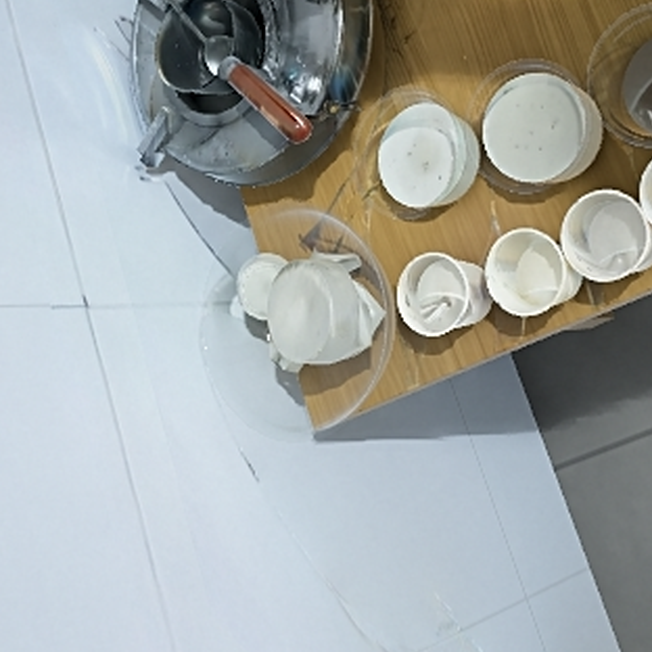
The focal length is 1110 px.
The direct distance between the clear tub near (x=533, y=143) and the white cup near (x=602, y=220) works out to 8 centimeters.
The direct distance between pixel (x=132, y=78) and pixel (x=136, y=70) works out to 1 centimeter.
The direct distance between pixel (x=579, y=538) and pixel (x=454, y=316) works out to 61 centimeters.
